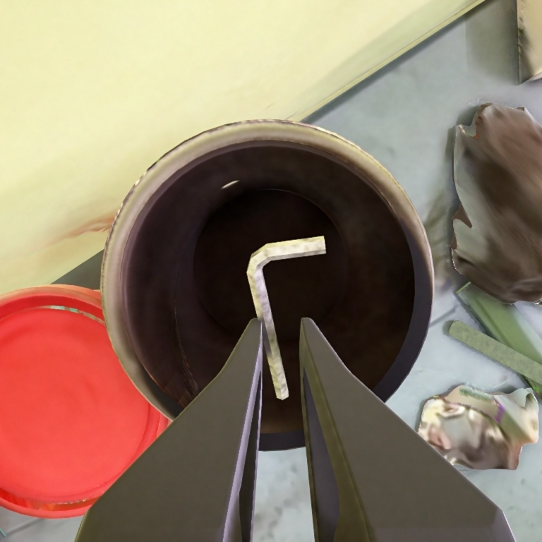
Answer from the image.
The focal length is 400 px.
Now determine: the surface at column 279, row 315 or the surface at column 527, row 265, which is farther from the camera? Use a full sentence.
Of the surface at column 279, row 315 and the surface at column 527, row 265, the more distant from the viewpoint is the surface at column 279, row 315.
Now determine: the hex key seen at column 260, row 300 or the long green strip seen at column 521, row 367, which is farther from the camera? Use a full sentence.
Of the hex key seen at column 260, row 300 and the long green strip seen at column 521, row 367, the more distant from the viewpoint is the long green strip.
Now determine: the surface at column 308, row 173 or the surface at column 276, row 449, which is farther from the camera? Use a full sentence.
Of the surface at column 308, row 173 and the surface at column 276, row 449, the more distant from the viewpoint is the surface at column 308, row 173.
